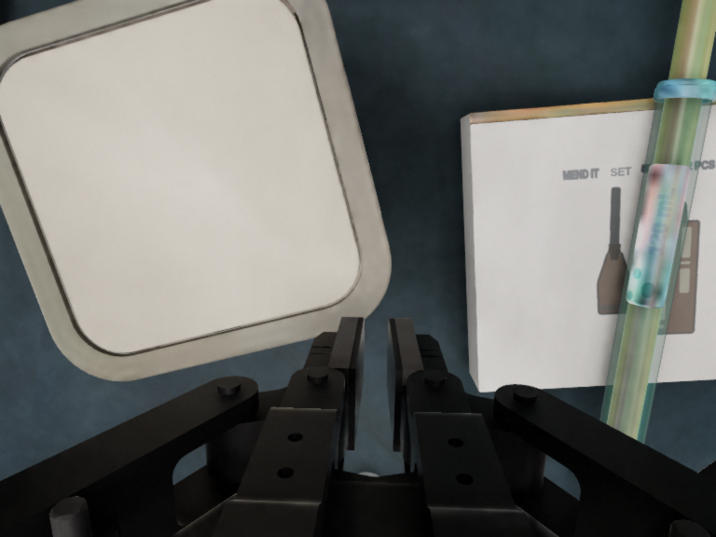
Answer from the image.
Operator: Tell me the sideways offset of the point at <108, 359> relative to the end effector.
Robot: left 105 mm
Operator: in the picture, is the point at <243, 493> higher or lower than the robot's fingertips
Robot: lower
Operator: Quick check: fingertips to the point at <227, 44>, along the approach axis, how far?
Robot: approx. 53 mm
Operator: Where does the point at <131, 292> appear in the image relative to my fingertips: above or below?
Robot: above
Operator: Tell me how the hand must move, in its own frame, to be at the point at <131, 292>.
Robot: left 94 mm / up 3 mm / forward 46 mm
